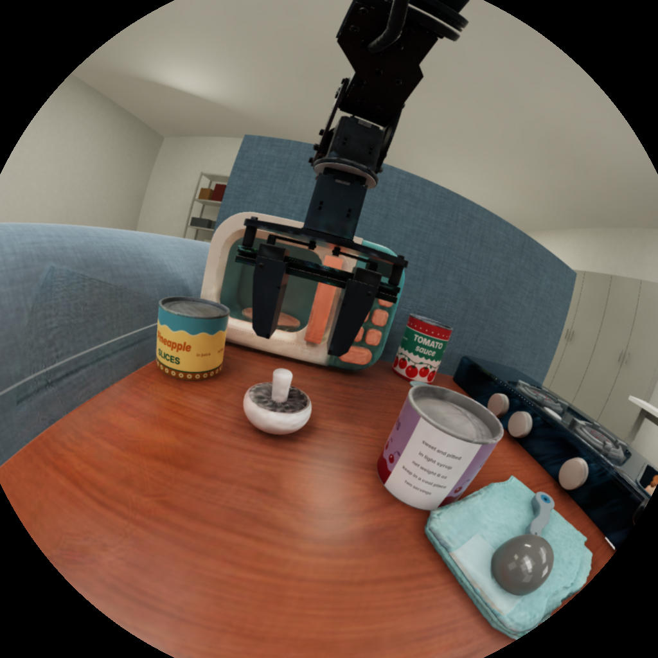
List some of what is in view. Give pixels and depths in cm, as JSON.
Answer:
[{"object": "purple can", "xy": [428, 478], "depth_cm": 10.9}, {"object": "pineapple can", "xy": [182, 326], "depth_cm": 16.5}, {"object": "grey round utensil", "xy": [499, 555], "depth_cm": 6.2}, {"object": "dark navy toy stove", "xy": [525, 408], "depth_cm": 20.7}]

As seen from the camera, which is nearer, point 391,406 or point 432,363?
point 391,406

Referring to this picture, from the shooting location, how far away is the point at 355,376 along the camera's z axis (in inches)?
11.45

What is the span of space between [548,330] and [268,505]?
1.977 ft

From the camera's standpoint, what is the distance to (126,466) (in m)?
0.084

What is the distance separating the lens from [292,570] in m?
0.067

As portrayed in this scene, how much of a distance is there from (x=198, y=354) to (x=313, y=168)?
15.7cm

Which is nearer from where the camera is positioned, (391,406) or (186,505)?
(186,505)

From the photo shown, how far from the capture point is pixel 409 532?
0.314 feet

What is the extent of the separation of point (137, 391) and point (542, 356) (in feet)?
2.226

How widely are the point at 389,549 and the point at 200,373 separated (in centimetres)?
18.0

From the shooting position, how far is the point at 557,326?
40.3 centimetres

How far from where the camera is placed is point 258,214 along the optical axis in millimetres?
238

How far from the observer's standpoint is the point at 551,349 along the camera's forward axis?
0.415 meters

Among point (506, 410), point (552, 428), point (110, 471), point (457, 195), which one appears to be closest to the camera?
point (110, 471)

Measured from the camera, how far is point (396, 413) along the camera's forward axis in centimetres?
22.5

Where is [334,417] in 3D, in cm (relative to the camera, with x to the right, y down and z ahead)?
(0.4, 7.2, 19.5)

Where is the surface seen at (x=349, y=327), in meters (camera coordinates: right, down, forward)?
(0.011, -0.001, 0.141)
